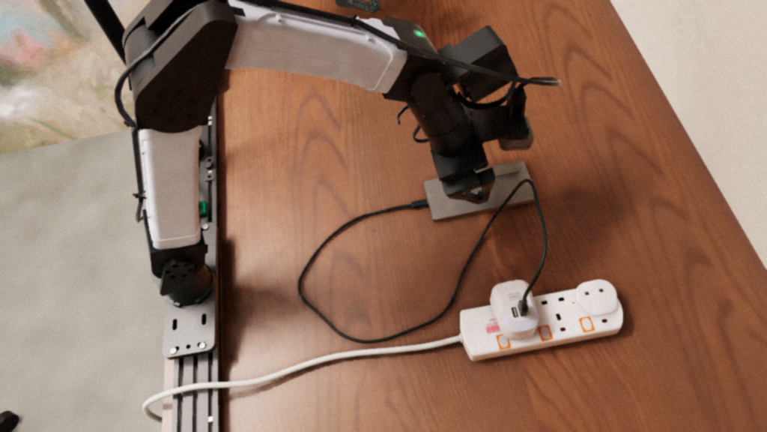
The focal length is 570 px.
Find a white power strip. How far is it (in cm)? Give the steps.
Position in the image: (484, 340)
Edges: (536, 296), (545, 347)
Size in pixels = sqrt((545 - 536)**2 + (347 - 296)**2) = 52 px
True size ~ 6.6 cm
Depth = focal length * true size / size in pixels = 570 * 6.6 / 52 = 72.3 cm
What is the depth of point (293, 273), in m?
0.834
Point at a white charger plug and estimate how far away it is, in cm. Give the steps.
Position in the image: (520, 330)
Edges: (506, 282), (523, 338)
Size in pixels = sqrt((523 - 506)**2 + (338 - 282)**2) = 59 px
True size ~ 7.3 cm
Depth = focal length * true size / size in pixels = 570 * 7.3 / 59 = 70.5 cm
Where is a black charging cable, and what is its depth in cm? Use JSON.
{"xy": [485, 229], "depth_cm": 82.1}
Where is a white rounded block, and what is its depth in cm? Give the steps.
Position in the image: (603, 299)
Edges: (578, 302), (616, 293)
Size in pixels = sqrt((616 - 578)**2 + (302 - 293)**2) = 39 px
True size ~ 5.1 cm
Depth = focal length * true size / size in pixels = 570 * 5.1 / 39 = 74.5 cm
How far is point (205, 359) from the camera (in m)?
0.759
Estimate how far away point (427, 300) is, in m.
0.790
